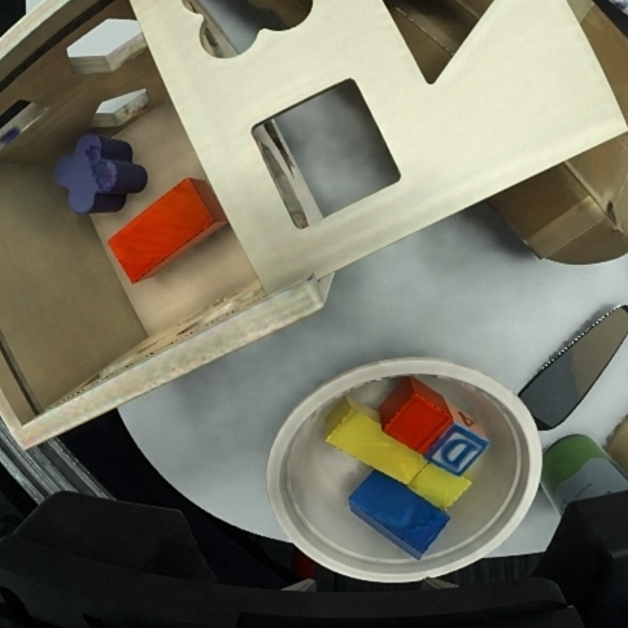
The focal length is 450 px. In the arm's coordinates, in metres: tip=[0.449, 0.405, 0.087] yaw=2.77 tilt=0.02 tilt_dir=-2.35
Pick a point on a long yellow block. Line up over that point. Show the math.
Long yellow block: pixel (349, 417)
Where the gripper would land: (363, 430)
Offset right in the picture ≈ -0.008 m
Offset up in the picture ≈ 0.010 m
Picture right, in the arm's axes = (cos(yaw), sin(yaw)) = (cos(2.77), sin(2.77)) = (-0.932, 0.363)
Picture up, in the arm's axes = (-sin(yaw), cos(yaw)) = (-0.363, -0.932)
Move = offset right * picture right + offset up * picture up = -0.008 * (-0.932, 0.363) + 0.010 * (-0.363, -0.932) = (0.004, -0.012) m
Target = tip + move = (0.449, 0.405) + (0.004, -0.012) = (0.453, 0.393) m
Distance to move = sqrt(0.004^2 + (-0.012)^2) = 0.013 m
Already lined up (within 0.02 m)? 0.013 < 0.02, so yes
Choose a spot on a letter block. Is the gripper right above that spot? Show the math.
Letter block: pixel (450, 449)
Where the gripper would land: (363, 430)
Offset right in the picture ≈ 0.049 m
Offset up in the picture ≈ -0.010 m
Picture right, in the arm's axes = (cos(yaw), sin(yaw)) = (cos(2.77), sin(2.77)) = (-0.932, 0.363)
Picture up, in the arm's axes = (-sin(yaw), cos(yaw)) = (-0.363, -0.932)
Move = offset right * picture right + offset up * picture up = 0.049 * (-0.932, 0.363) + (-0.010) * (-0.363, -0.932) = (-0.042, 0.027) m
Target = tip + move = (0.449, 0.405) + (-0.042, 0.027) = (0.407, 0.432) m
Distance to move = sqrt((-0.042)^2 + 0.027^2) = 0.050 m
Lined up (within 0.02 m)? 0.050 >= 0.02, so no
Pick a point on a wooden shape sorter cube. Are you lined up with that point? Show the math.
Wooden shape sorter cube: pixel (1, 266)
Where the gripper would land: (363, 430)
Offset right in the picture ≈ -0.160 m
Offset up in the picture ≈ 0.107 m
Picture right, in the arm's axes = (cos(yaw), sin(yaw)) = (cos(2.77), sin(2.77)) = (-0.932, 0.363)
Picture up, in the arm's axes = (-sin(yaw), cos(yaw)) = (-0.363, -0.932)
Move = offset right * picture right + offset up * picture up = -0.160 * (-0.932, 0.363) + 0.107 * (-0.363, -0.932) = (0.110, -0.158) m
Target = tip + move = (0.449, 0.405) + (0.110, -0.158) = (0.559, 0.247) m
Distance to move = sqrt(0.110^2 + (-0.158)^2) = 0.193 m
Lined up (within 0.02 m)? 0.193 >= 0.02, so no
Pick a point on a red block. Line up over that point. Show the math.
Red block: pixel (165, 230)
Where the gripper would land: (363, 430)
Offset right in the picture ≈ -0.102 m
Offset up in the picture ≈ 0.116 m
Picture right, in the arm's axes = (cos(yaw), sin(yaw)) = (cos(2.77), sin(2.77)) = (-0.932, 0.363)
Picture up, in the arm's axes = (-sin(yaw), cos(yaw)) = (-0.363, -0.932)
Move = offset right * picture right + offset up * picture up = -0.102 * (-0.932, 0.363) + 0.116 * (-0.363, -0.932) = (0.053, -0.145) m
Target = tip + move = (0.449, 0.405) + (0.053, -0.145) = (0.502, 0.260) m
Distance to move = sqrt(0.053^2 + (-0.145)^2) = 0.154 m
Already lined up (within 0.02 m)? 0.154 >= 0.02, so no
